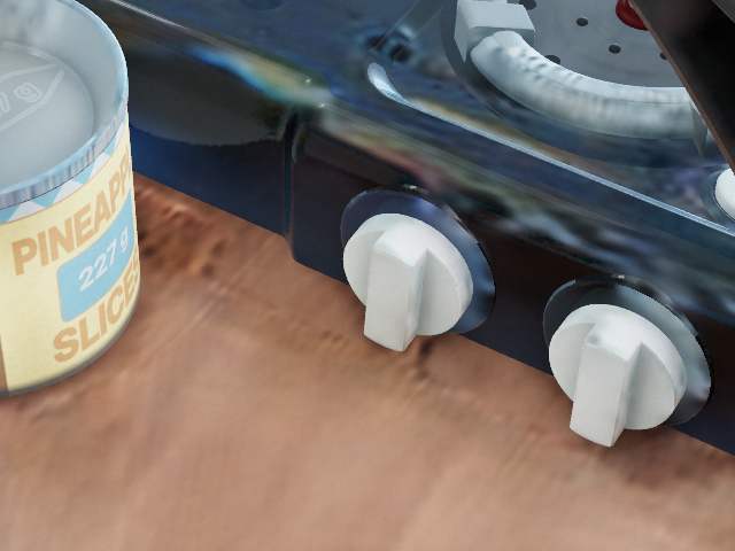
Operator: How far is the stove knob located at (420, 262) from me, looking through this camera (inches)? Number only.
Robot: 17.7
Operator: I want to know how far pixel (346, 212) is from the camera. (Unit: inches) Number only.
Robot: 18.4
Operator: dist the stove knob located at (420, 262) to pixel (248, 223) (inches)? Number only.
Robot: 2.4
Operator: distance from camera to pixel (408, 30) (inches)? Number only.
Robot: 18.9
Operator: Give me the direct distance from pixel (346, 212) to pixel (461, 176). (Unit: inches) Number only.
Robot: 1.2
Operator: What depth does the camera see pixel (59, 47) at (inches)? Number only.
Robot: 18.2
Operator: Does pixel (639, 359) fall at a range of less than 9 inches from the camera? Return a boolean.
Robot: false
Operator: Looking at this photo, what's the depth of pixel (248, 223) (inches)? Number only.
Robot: 19.6
